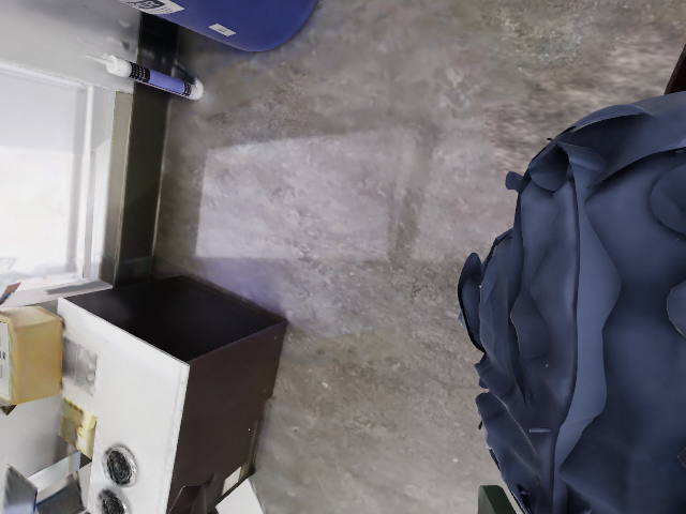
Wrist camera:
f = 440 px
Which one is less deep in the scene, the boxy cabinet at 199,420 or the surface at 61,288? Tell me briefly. The boxy cabinet at 199,420.
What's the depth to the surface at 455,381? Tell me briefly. 1.24 m, roughly.
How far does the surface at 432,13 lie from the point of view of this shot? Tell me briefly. Close to 1.15 m.
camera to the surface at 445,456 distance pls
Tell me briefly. The depth is 1.28 m.
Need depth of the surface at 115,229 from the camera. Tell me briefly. Its depth is about 1.57 m.
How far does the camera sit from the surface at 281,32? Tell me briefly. It's roughly 1.28 m from the lens.
